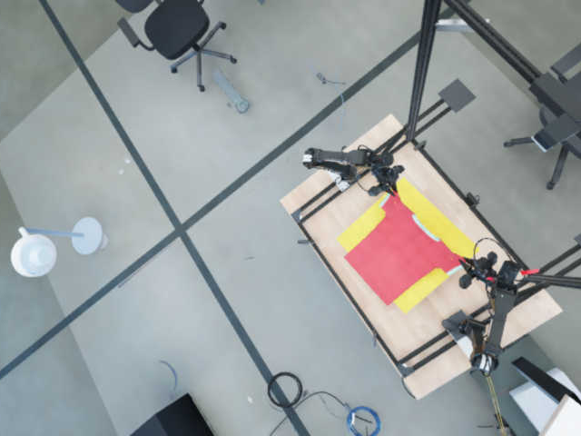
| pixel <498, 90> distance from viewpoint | 8.1 ft. |
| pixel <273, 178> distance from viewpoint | 9.3 ft. |
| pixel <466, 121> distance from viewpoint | 8.2 ft. |
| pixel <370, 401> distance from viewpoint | 8.0 ft. |
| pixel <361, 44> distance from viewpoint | 9.1 ft. |
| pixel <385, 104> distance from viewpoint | 8.8 ft. |
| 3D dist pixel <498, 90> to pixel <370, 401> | 7.6 ft. |
